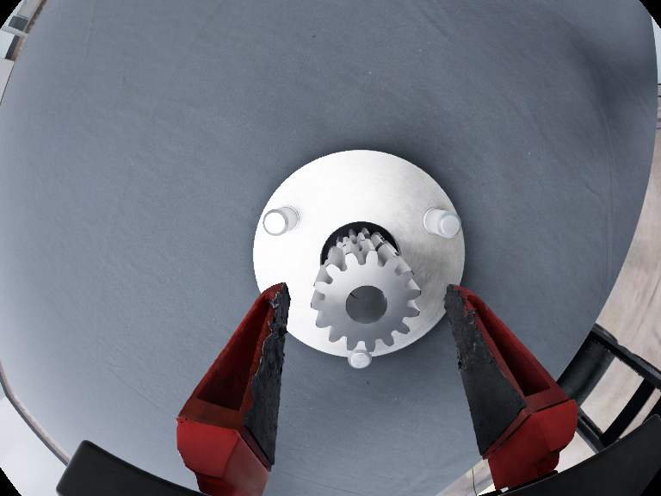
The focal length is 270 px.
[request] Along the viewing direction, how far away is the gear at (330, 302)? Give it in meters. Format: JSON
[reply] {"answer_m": 0.101}
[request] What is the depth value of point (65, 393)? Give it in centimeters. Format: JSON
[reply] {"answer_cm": 24.4}
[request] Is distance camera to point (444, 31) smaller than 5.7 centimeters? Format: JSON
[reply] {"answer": false}
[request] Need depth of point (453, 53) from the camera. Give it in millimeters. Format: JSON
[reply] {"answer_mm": 144}
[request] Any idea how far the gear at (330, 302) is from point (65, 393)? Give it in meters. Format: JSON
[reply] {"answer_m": 0.498}
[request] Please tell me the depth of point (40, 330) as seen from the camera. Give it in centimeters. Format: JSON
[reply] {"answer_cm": 22.2}
